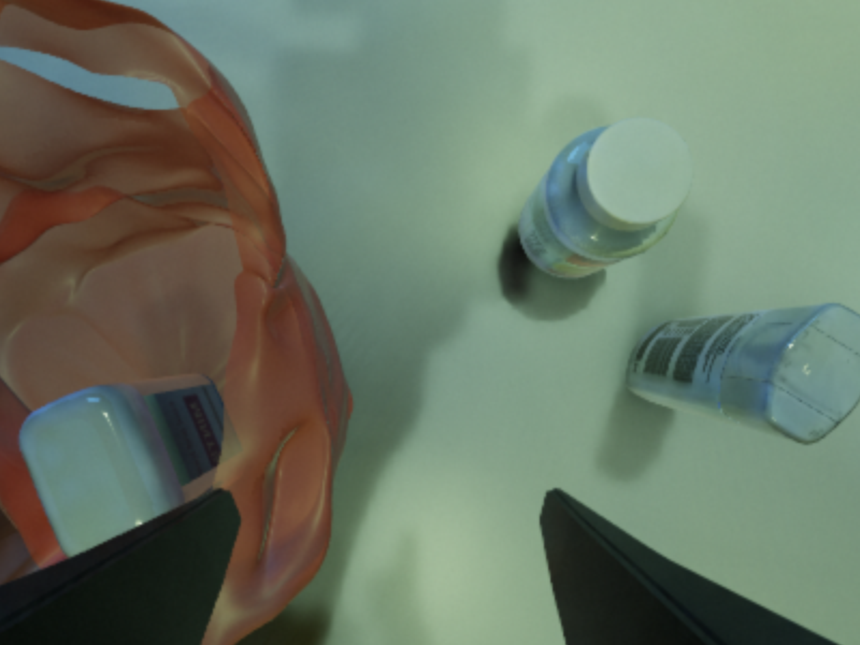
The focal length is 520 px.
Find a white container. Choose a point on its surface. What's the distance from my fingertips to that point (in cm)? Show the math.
Where the fingertips would meet: at (389, 503), depth: about 10.8 cm
White container: at (701, 349), depth: about 21.0 cm
Forward = object depth - fingertip depth = 21.0 - 10.8 = 10.2 cm
Right of the fingertips: about 12.0 cm
Down from the fingertips: about -2.8 cm
Total distance = sqrt(forward^2 + right^2 + down^2) = sqrt(10.2^2 + 12.0^2 + (-2.8)^2) = 16.0 cm
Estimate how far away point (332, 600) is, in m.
0.278
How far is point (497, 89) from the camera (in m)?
0.287
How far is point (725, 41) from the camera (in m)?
0.287
